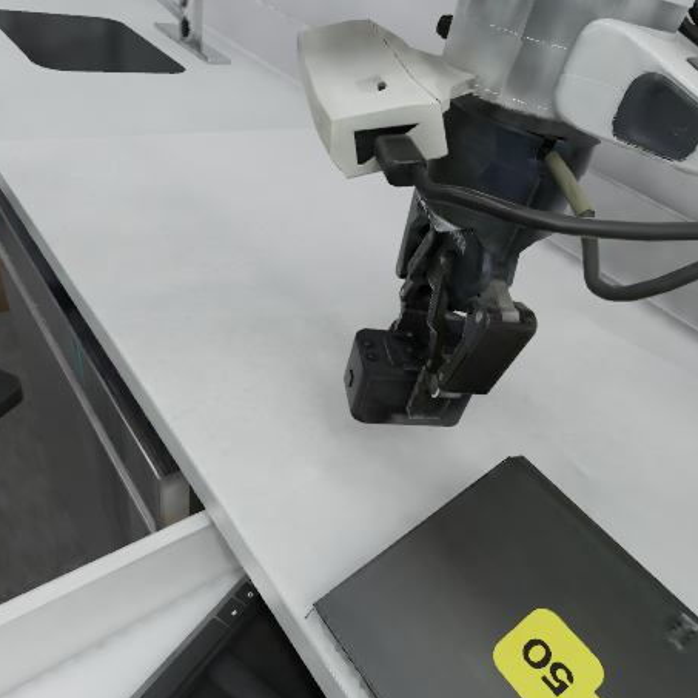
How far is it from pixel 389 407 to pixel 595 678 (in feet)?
0.585

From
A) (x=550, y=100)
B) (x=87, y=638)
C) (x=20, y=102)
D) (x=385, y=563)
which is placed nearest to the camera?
(x=550, y=100)

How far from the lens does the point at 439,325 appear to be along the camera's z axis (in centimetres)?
29.8

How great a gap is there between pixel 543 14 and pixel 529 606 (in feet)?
0.897

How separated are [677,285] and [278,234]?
1.787 ft

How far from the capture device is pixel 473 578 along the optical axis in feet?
0.993

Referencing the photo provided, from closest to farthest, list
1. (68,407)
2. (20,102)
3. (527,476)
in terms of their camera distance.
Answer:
1. (527,476)
2. (68,407)
3. (20,102)

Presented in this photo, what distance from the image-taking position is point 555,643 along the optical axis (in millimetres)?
279

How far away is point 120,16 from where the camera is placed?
1.319m

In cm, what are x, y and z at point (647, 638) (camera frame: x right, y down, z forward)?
(15.6, 15.2, 28.1)

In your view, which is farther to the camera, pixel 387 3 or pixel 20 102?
pixel 387 3

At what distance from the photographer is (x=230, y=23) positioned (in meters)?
1.312

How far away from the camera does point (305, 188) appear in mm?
778

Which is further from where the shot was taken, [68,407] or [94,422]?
[68,407]

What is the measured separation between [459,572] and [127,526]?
44.8cm

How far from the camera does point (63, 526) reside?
123.5 centimetres

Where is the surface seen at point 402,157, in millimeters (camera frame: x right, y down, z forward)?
(16, -57, 170)

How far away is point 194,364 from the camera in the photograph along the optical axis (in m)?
0.460

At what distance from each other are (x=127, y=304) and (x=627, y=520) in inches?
17.90

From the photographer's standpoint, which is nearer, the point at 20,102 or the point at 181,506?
the point at 181,506

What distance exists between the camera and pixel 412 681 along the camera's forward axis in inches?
10.59

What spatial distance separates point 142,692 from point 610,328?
23.00 inches

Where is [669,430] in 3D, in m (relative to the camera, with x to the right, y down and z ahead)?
(0.299, 0.077, 0.514)
